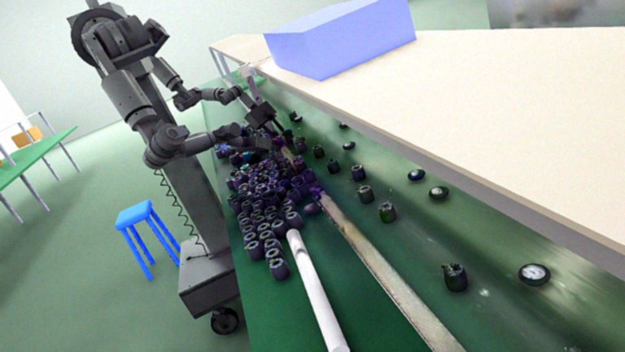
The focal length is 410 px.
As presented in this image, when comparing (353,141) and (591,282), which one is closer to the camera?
(591,282)

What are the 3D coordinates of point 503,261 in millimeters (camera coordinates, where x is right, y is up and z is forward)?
(439, -197, 932)

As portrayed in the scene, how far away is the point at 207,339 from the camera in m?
2.20

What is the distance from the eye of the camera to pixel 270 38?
1.43 meters

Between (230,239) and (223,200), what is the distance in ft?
1.27

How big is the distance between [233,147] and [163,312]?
4.744 ft

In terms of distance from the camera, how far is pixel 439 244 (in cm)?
106.1

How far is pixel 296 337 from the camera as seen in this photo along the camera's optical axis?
945mm

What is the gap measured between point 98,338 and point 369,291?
7.538ft

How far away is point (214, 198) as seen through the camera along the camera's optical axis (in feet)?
6.63

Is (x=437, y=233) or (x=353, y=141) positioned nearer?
(x=437, y=233)

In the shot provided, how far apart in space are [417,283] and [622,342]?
0.39 metres

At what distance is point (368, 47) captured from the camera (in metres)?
1.06

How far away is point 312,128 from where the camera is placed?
2.30 metres

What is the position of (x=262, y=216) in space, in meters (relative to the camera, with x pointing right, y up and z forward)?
(-0.178, -0.143, 1.443)

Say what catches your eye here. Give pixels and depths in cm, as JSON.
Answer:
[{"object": "black-rimmed disc", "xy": [531, 270], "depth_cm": 85.4}, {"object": "blue box", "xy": [351, 39], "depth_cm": 104.1}]

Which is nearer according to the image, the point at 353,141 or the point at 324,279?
the point at 324,279

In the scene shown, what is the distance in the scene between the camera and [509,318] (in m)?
0.80
